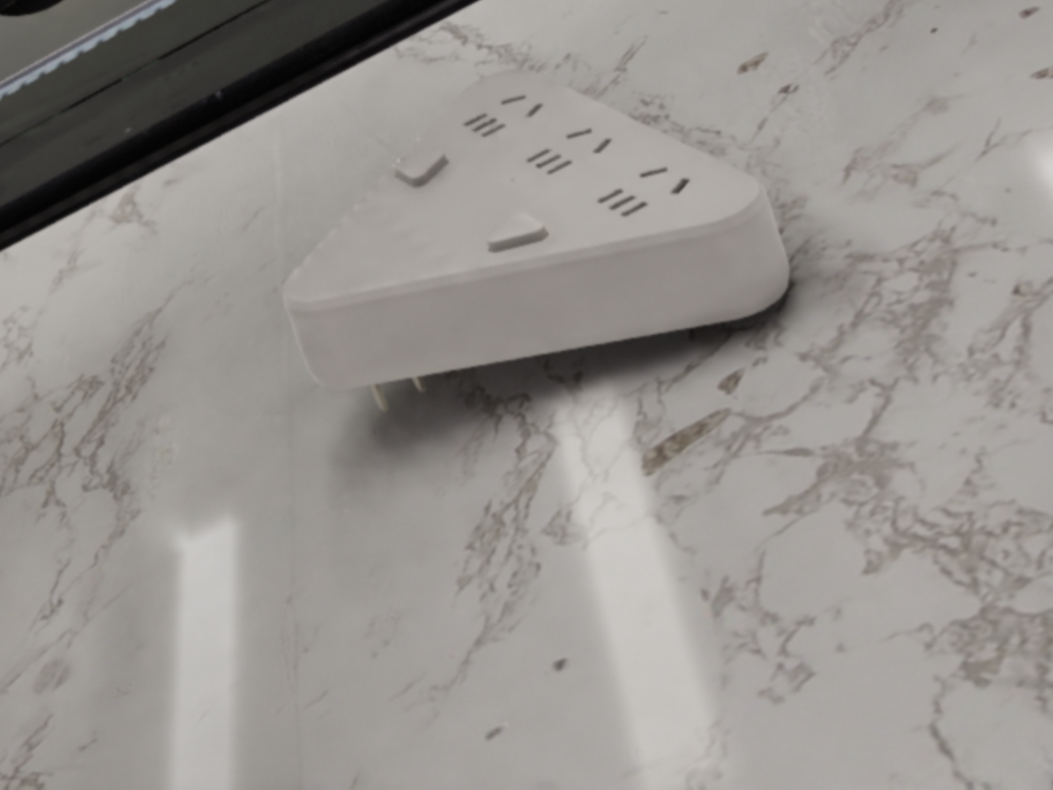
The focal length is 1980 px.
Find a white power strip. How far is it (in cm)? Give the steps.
Pixel: (542, 248)
Opposite edges: (284, 282), (731, 165)
Apparent span = √((731 - 284)² + (282 - 165)²) = 462 px
Physical span ≈ 12.7 cm
Distance = focal length × physical span / apparent span = 1980 × 12.7 / 462 = 54.4 cm
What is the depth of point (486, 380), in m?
0.57
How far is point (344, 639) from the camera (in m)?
0.51
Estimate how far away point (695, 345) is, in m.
0.53
